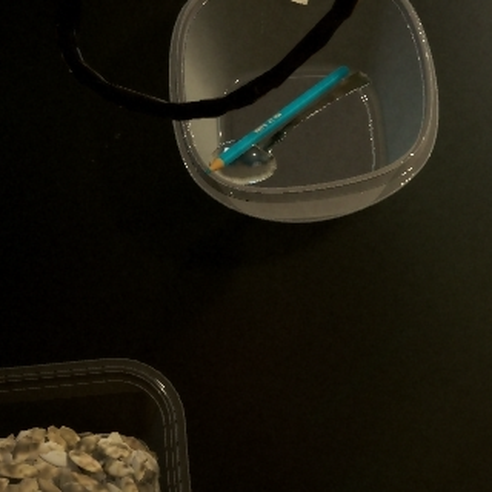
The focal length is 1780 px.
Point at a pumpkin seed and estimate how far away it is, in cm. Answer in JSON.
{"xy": [113, 471], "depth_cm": 103.1}
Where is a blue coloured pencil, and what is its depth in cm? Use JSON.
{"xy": [266, 125], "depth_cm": 108.9}
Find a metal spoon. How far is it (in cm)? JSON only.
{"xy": [245, 172], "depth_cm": 109.0}
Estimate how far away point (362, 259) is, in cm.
113.1
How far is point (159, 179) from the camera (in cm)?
114.5
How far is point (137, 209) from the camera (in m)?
1.14
